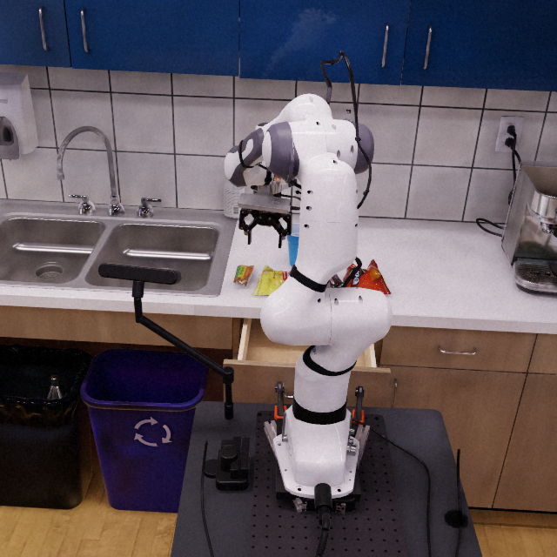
If I'm looking through this camera, how far away is the surface at x=401, y=326? Use metres. A rough figure will do. Answer: 2.0 m
ok so the surface at x=424, y=299 and the surface at x=39, y=231, which one is further away from the camera in this shot Answer: The surface at x=39, y=231
i need the depth for the drip tray at pixel x=543, y=279
Use metres. A rough figure will do. Answer: 2.1 m
Compute the depth of the surface at x=314, y=365 in camera coordinates. Use metres. A rough figure will do. Answer: 1.4 m
camera to the surface at x=246, y=121 distance pls
Use metres. A rough figure will do. Answer: 2.3 m
How far does the drip tray at pixel x=543, y=279 sit from the surface at x=151, y=96? Use metres. A rough figure will do. Answer: 1.4 m
Estimate depth: the surface at x=151, y=96. Use metres. A rough figure will do. Answer: 2.3 m
Tell me the distance from the viewpoint to the surface at x=516, y=256. Use metres. A rough figure will do. Answer: 2.2 m
